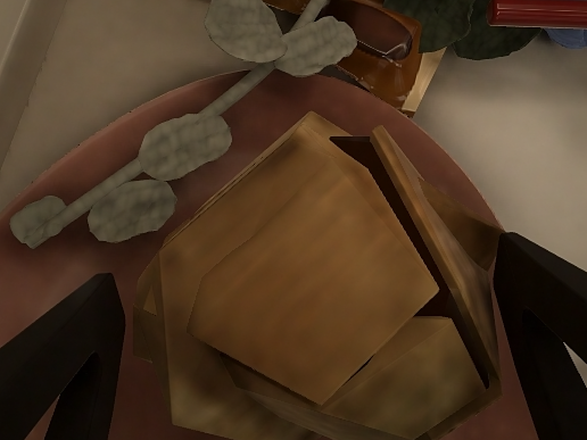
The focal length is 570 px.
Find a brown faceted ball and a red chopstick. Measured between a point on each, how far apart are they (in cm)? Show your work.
Brown faceted ball: pixel (261, 302), depth ~ 8.7 cm
Red chopstick: pixel (538, 9), depth ~ 15.2 cm
Difference across the image ~ 9.0 cm
Depth difference = 15.2 - 8.7 = 6.5 cm
Distance = sqrt(difference across the image**2 + depth difference**2) = sqrt(9.0**2 + 6.5**2) = 11.1 cm
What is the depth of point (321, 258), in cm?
9.0
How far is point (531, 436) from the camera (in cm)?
14.1
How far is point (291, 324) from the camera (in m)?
0.09
